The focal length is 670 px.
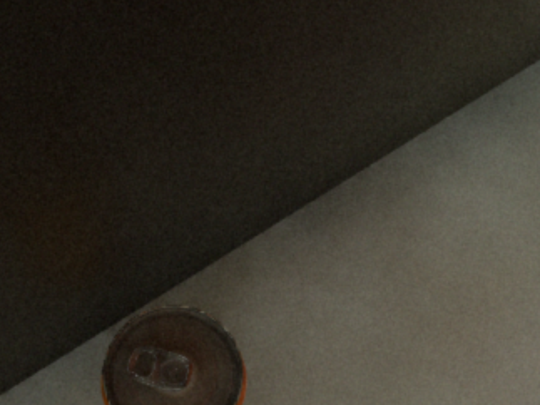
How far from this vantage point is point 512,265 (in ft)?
1.308

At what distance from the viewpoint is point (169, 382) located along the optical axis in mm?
243

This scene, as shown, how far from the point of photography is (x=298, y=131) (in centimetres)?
30.9

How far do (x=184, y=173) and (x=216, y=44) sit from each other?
68mm

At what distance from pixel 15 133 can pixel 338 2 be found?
0.402 ft

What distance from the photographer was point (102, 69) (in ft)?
0.615

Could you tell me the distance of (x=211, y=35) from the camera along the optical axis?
0.209 metres

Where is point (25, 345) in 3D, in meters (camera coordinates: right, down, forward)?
(-0.115, 0.067, 0.301)

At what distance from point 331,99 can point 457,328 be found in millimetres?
155

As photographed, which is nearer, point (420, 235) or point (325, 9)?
point (325, 9)

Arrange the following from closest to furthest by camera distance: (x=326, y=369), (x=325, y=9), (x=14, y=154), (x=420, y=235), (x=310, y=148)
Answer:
1. (x=14, y=154)
2. (x=325, y=9)
3. (x=310, y=148)
4. (x=326, y=369)
5. (x=420, y=235)

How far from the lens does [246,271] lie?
0.378 m

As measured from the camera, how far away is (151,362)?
24.7 centimetres

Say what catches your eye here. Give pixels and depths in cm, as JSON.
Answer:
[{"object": "drink can", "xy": [169, 400], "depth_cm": 24.1}]

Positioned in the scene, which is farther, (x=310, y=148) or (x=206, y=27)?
(x=310, y=148)

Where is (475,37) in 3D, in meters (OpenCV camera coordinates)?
(0.103, -0.082, 0.361)

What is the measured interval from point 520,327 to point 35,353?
0.262m

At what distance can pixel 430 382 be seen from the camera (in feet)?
1.181
